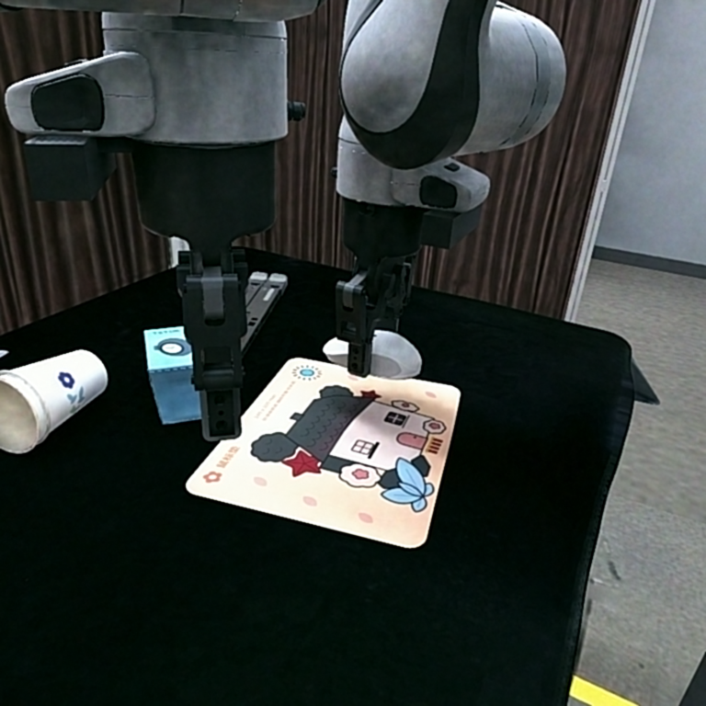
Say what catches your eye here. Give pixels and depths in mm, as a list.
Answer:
- white mouse [392, 350]: 583 mm
- cartoon mousepad [353, 481]: 530 mm
- white paper cup [75, 370]: 573 mm

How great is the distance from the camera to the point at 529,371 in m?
0.735

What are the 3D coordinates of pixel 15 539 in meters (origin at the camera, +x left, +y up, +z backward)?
(0.254, -0.140, -0.451)

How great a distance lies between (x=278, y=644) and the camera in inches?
15.19

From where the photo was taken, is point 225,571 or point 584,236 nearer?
point 225,571

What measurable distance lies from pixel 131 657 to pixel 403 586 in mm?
185

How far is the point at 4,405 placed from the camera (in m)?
0.562

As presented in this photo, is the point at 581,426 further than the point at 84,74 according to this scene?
Yes

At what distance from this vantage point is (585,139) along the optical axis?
1.262 meters

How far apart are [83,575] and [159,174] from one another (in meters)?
0.294

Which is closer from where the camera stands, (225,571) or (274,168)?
(274,168)

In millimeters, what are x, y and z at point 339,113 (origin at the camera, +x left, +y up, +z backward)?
(29, 525, -1318)

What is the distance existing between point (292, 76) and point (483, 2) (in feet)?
3.205

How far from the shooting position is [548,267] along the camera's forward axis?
1.398 m

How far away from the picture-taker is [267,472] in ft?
1.752

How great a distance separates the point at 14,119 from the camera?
0.271m

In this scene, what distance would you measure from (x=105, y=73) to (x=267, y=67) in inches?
2.87

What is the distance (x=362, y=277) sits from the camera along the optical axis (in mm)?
533
